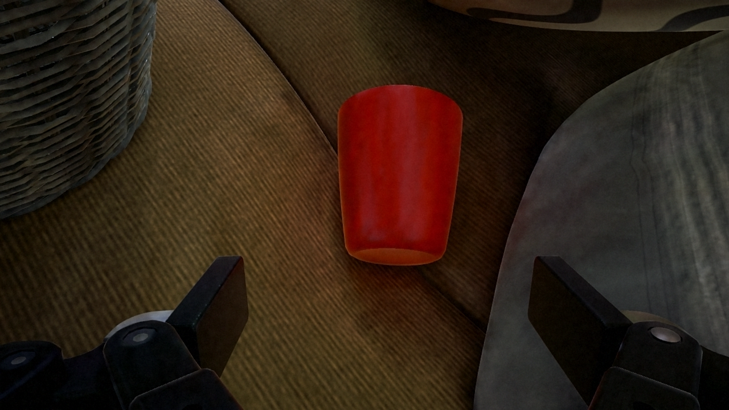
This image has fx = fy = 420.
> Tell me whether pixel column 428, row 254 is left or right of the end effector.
right
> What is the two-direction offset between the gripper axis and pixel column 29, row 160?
left: 14.7 cm / up: 2.7 cm
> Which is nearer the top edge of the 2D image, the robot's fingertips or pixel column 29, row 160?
pixel column 29, row 160
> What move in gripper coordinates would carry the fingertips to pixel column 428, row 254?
right: 2.7 cm / down: 3.1 cm / forward: 8.1 cm
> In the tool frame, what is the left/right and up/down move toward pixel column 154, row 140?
left: 12.5 cm / up: 2.5 cm
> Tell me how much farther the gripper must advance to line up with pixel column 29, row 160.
roughly 4.7 cm
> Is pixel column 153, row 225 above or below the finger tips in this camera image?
above
